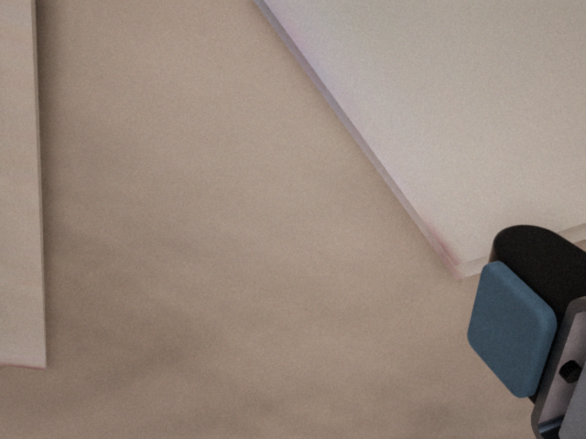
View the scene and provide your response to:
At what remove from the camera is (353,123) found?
0.147 m

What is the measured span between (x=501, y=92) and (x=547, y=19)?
0.017 m

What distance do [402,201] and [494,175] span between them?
2.3 cm

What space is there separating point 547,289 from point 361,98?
0.051 m

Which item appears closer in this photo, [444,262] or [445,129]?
[445,129]

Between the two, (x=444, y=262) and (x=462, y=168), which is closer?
(x=462, y=168)

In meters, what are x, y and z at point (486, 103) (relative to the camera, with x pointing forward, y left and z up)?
(0.142, -0.039, 0.024)

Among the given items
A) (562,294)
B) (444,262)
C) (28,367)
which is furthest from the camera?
(28,367)

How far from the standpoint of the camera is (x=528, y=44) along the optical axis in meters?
0.132

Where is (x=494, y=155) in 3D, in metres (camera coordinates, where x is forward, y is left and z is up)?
(0.153, -0.044, 0.014)

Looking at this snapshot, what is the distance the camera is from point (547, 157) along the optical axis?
15.4 cm

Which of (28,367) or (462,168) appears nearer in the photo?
(462,168)

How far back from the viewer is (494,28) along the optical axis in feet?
0.424

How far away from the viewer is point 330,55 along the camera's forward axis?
134mm

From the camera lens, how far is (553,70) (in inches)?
5.36

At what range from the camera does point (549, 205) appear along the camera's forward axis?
0.166m

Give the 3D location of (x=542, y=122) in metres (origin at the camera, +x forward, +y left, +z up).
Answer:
(0.146, -0.052, 0.020)

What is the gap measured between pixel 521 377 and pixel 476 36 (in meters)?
0.064

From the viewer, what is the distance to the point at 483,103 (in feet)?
0.468

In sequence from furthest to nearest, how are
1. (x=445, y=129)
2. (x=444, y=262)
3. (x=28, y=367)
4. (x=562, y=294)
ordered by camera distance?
(x=28, y=367) → (x=444, y=262) → (x=445, y=129) → (x=562, y=294)

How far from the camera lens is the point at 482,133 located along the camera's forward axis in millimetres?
148
